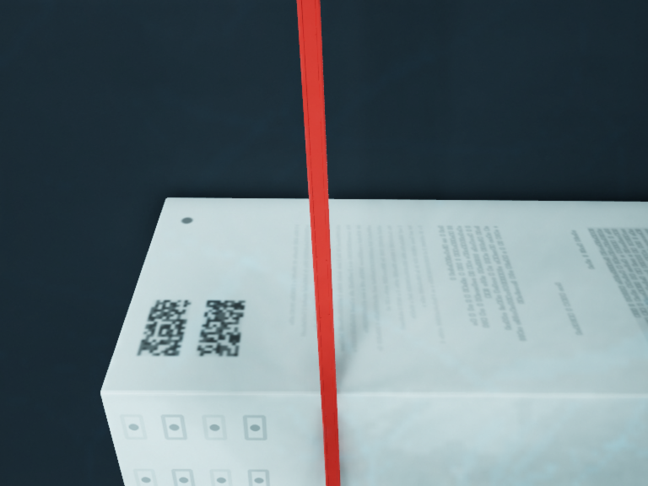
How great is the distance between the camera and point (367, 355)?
0.23 meters

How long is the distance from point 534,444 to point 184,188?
174mm

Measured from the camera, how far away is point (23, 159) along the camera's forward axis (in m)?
0.29

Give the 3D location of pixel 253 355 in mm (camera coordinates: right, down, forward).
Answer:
(-23, 37, 225)

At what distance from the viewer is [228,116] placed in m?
0.28

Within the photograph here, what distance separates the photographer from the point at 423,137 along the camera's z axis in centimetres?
28.5

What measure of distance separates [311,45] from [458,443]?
0.14 meters

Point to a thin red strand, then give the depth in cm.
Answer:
(318, 197), 17.3 cm

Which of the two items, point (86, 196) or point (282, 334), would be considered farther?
point (86, 196)

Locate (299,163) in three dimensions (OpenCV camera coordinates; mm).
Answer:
(-10, -34, 292)

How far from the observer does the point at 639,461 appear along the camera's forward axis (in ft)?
0.76

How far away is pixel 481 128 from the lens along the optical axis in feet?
0.93

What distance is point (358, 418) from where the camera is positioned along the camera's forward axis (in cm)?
21.9

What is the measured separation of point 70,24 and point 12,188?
82 millimetres

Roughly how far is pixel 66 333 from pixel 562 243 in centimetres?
24.2

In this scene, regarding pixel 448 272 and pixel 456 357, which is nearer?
pixel 456 357

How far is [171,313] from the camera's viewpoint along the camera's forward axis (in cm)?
24.1

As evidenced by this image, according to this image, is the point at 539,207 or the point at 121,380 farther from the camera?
the point at 539,207
